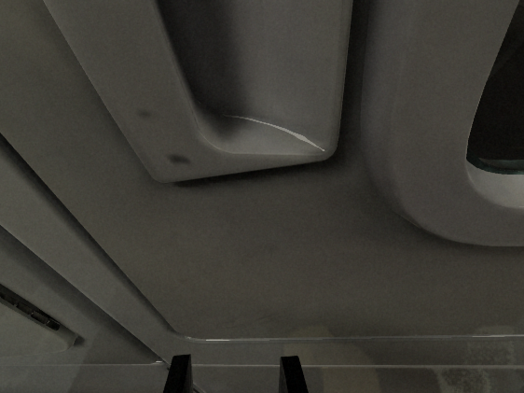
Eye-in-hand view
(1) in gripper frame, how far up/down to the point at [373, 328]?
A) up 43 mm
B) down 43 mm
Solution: B
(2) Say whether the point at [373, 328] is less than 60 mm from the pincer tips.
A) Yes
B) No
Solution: B
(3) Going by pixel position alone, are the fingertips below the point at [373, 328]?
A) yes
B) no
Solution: A
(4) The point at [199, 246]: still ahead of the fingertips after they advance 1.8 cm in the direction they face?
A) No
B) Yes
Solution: B
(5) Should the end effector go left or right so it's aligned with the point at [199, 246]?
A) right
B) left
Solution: B
